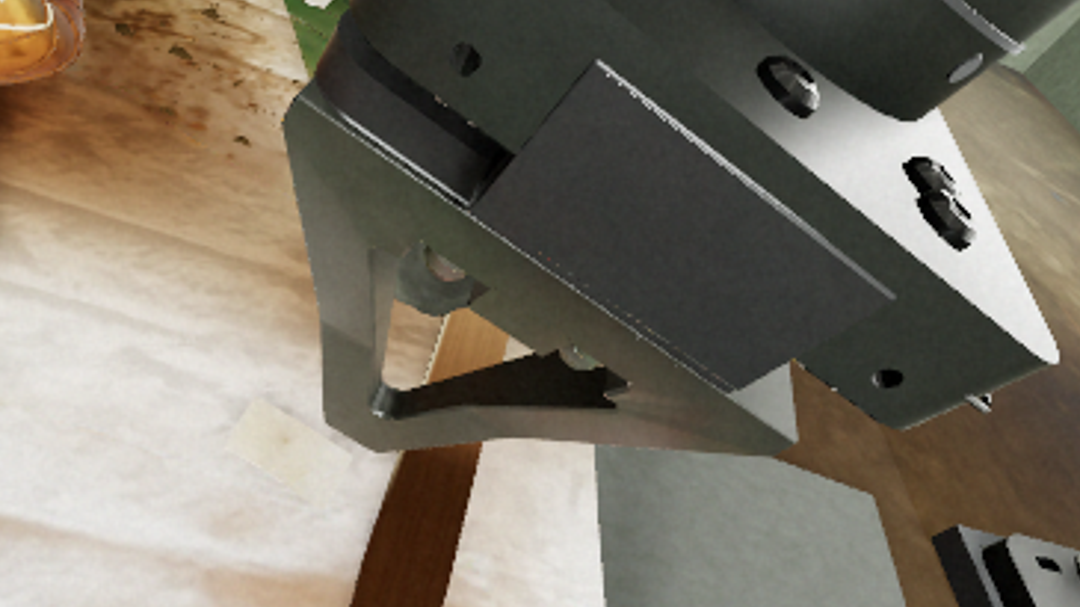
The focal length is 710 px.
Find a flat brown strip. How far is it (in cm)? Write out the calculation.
Position in the image: (418, 516)
Opposite edges: (373, 533), (455, 560)
Size in pixels = sqrt((455 - 373)**2 + (560 - 533)**2) = 86 px
Real size ~ 2.2 cm
Distance from the camera = focal length * real size / size in pixels = 710 * 2.2 / 86 = 18.2 cm
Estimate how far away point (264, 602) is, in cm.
16.2
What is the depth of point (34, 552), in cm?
15.2
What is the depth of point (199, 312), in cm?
20.6
